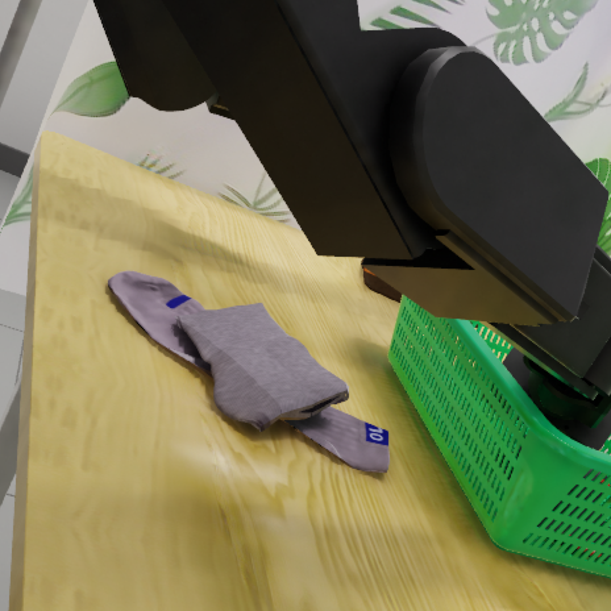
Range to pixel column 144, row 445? Approx. 23.5 inches
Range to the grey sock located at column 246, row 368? Approx. 27.4 inches
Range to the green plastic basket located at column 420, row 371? Approx. 32.7 inches
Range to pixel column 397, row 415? Approx. 32.1 inches
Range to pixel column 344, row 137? Approx. 15.9 inches
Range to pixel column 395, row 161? Approx. 16.2 inches
